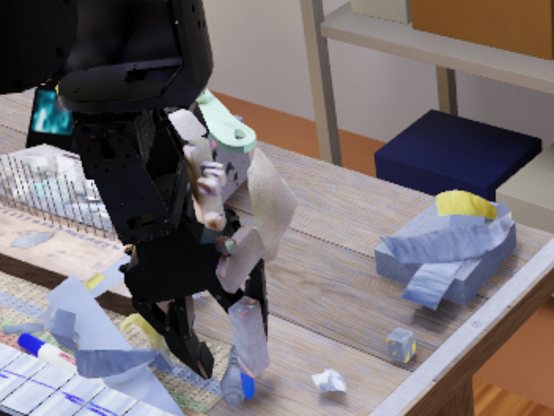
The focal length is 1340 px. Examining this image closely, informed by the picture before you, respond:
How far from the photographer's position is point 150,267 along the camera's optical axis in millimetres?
995

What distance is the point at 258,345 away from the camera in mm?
963

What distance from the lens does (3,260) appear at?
1.250m

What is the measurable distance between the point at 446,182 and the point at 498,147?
0.141m

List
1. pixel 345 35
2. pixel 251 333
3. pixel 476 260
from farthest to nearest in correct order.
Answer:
pixel 345 35
pixel 476 260
pixel 251 333

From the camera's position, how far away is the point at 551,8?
2175mm

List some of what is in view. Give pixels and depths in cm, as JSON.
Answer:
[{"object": "curled strip", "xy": [477, 243], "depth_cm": 113.3}, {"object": "wooden fret wire holder board", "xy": [46, 265], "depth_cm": 122.0}]

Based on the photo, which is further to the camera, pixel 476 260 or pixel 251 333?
pixel 476 260

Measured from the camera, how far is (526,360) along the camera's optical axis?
94.68 inches

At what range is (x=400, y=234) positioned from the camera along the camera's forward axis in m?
1.179

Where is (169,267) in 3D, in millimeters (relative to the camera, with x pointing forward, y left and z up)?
(993, 79, -44)

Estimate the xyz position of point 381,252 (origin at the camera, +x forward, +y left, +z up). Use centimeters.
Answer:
(116.1, -9.1, -3.9)

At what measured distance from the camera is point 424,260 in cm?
113.3

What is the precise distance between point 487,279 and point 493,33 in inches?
47.30

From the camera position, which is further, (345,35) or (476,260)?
(345,35)

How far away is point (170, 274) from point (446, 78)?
1936 mm

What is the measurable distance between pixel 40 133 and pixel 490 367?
1.209 meters

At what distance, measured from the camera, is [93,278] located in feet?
3.782
